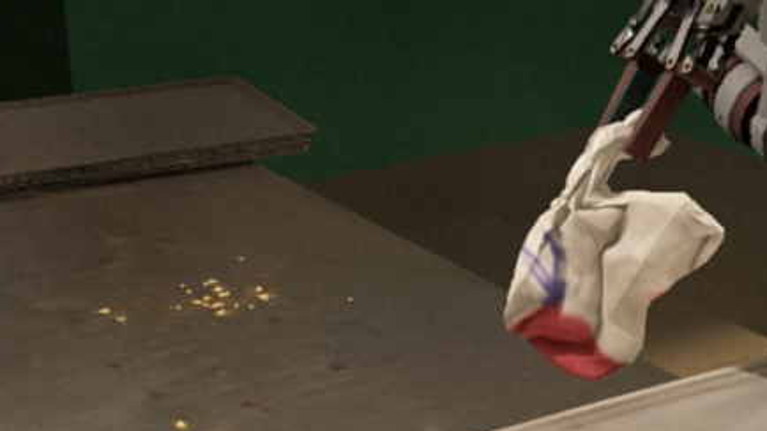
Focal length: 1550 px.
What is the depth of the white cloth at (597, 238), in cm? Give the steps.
Physical size ≈ 10.2 cm
Opposite edges: (551, 204), (667, 289)
Size in the image = √((667 - 551)² + (289 - 204)²) = 144 px
Depth = focal length × physical size / size in the image = 1550 × 10.2 / 144 = 109.8 cm
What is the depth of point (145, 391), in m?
1.268
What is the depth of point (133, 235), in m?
1.636
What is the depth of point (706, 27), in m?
1.057
